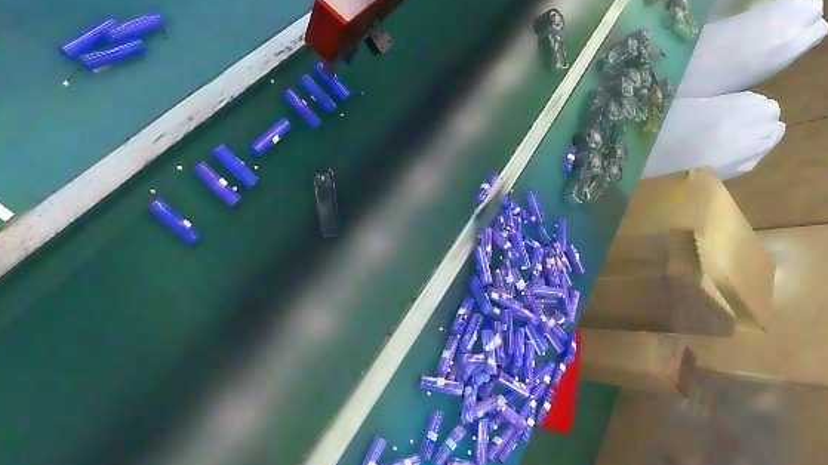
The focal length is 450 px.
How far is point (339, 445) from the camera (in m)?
0.611
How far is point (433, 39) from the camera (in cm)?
86.6
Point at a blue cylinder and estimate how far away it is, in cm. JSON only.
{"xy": [82, 46], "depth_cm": 50.4}
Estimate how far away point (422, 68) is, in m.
0.837
